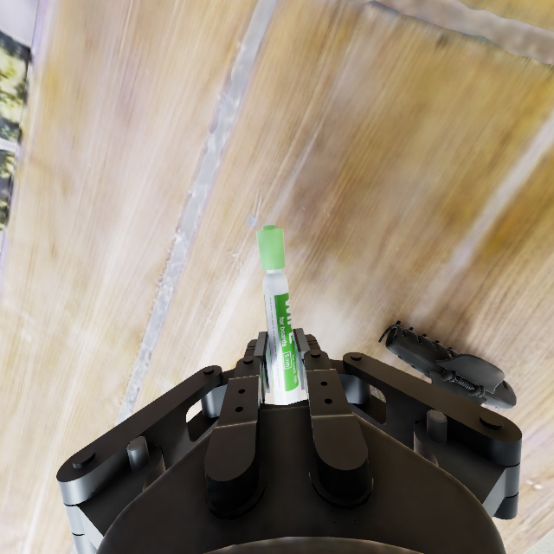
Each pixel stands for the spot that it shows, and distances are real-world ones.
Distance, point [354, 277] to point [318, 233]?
~5.7 cm
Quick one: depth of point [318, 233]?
That's 22.4 cm.
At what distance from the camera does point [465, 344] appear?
It's 21.1 cm away.
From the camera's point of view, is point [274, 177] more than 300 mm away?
No.
